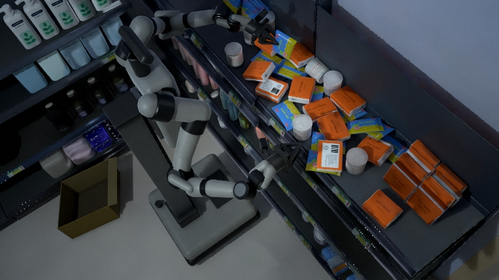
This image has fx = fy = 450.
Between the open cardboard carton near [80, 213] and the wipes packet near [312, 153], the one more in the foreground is the wipes packet.
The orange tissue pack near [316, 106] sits 6 feet from the camera.
